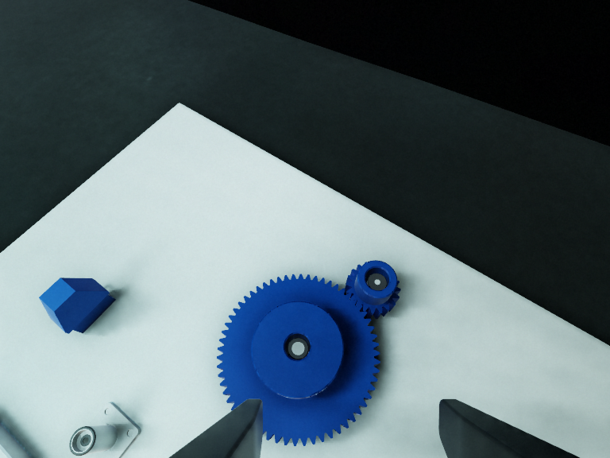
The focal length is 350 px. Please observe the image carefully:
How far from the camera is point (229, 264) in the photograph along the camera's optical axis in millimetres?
162

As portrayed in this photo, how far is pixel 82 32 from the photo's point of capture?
9.93 inches

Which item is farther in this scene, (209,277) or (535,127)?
(535,127)

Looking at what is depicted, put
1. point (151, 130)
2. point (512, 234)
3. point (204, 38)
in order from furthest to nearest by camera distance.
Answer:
point (204, 38), point (151, 130), point (512, 234)

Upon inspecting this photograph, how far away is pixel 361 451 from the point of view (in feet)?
0.419

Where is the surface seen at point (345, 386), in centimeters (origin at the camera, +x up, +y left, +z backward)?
(-5.7, -1.5, -12.8)

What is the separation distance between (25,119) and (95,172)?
0.243 feet

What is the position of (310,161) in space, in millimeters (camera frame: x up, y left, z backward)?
(38, -3, -197)

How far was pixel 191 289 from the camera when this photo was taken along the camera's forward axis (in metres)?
0.156

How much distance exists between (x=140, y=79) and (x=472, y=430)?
0.828 feet

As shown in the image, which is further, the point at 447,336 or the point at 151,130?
the point at 151,130

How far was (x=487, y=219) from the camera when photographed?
0.178 m

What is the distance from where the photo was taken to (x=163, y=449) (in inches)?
5.05

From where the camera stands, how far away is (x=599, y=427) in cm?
13.0

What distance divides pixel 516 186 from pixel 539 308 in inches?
2.70

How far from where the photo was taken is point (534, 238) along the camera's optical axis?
173mm

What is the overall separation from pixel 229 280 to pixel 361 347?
0.065m

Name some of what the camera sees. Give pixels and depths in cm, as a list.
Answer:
- small blue block (67, 304): 13.0 cm
